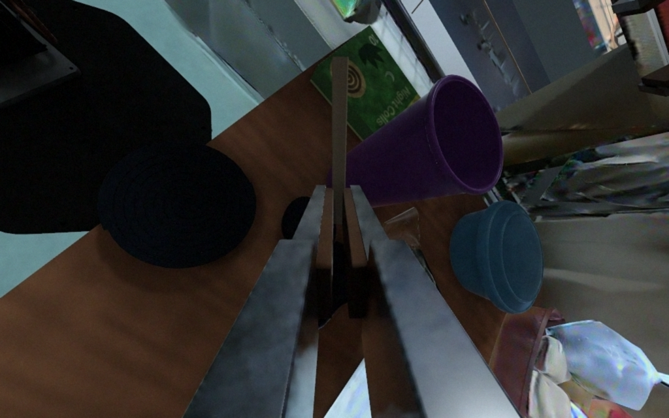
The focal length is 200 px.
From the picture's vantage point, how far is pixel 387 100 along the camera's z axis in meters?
0.312

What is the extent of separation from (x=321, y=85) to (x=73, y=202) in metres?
0.630

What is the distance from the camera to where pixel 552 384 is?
1.118 feet

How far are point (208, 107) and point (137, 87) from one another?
0.162 meters

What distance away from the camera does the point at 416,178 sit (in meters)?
0.155

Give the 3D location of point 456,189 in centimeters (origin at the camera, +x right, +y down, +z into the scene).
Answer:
(8.9, -1.4, 14.6)

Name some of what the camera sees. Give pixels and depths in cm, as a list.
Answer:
- blue lidded container (505, 273): 31.1 cm
- purple plastic cup (454, 134): 19.5 cm
- black ridged disc (185, 226): 18.5 cm
- wooden stick (340, 79): 6.3 cm

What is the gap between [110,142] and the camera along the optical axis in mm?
505

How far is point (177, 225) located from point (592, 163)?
697mm

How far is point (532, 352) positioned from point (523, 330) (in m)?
0.044

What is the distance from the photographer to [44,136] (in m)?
0.455

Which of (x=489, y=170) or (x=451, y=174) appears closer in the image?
(x=451, y=174)

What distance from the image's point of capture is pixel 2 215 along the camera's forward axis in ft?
1.368

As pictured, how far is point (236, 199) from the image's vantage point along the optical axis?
0.207 meters

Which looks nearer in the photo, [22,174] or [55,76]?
[22,174]

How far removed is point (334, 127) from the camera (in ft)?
0.224

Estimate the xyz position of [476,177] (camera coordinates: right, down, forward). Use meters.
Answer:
(0.122, -0.027, 0.173)

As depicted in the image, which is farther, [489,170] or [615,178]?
[615,178]
